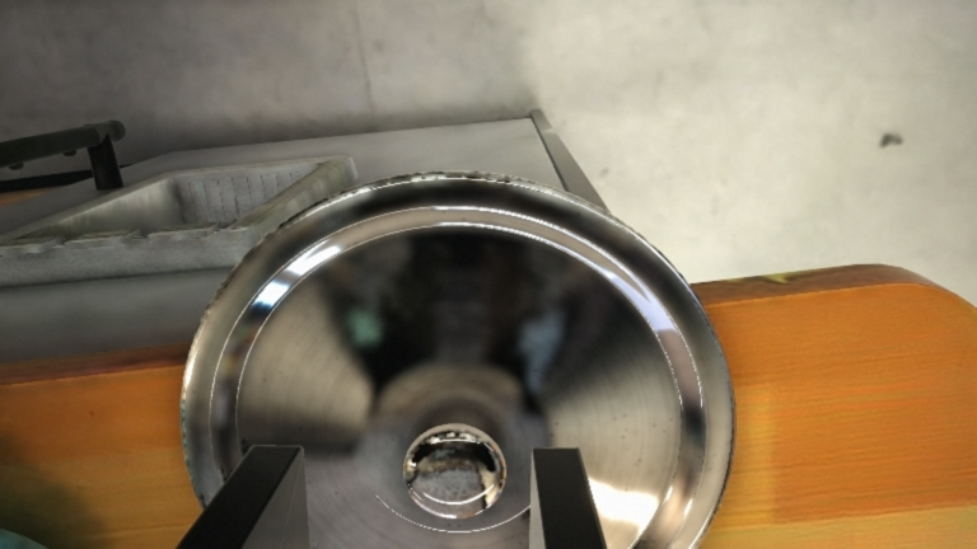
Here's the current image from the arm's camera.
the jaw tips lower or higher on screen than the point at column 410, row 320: lower
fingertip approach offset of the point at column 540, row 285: 22 mm
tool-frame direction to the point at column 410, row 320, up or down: up
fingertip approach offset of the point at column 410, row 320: 22 mm
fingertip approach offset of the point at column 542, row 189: 18 mm
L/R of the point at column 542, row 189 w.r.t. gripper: right
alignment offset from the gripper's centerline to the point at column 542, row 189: 19 mm right; 44 mm up
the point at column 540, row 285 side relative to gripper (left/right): right
